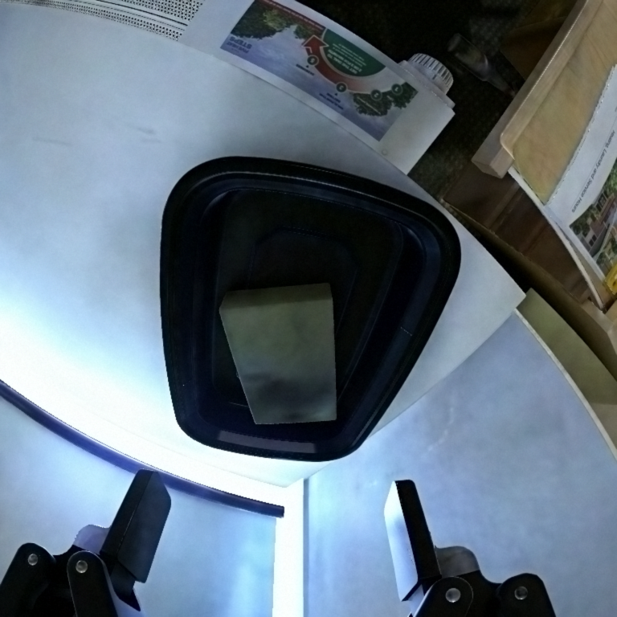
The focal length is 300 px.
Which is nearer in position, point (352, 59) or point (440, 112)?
point (352, 59)

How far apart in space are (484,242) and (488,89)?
1.831 ft

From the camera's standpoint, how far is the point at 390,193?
119mm

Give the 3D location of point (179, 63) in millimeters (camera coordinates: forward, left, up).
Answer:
(115, 70, 133)

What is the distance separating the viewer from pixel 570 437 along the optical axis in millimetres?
123

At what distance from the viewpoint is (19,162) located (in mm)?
129

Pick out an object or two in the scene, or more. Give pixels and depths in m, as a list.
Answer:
- bottle (456,47): 0.570 m
- sponge (299,375): 0.202 m

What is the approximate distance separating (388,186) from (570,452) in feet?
0.610

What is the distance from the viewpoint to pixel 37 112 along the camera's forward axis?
0.369 ft

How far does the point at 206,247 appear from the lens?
0.528 ft

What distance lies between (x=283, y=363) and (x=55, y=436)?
28.9cm

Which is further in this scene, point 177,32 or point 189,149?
point 177,32

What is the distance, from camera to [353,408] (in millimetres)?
221

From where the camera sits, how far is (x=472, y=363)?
22.6cm

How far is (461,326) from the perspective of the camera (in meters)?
0.215

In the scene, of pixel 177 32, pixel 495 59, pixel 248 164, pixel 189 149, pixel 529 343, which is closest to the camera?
pixel 248 164

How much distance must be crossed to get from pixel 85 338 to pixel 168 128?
0.632 feet

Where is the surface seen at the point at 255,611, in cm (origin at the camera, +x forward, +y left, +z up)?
(20.9, 5.8, -33.5)
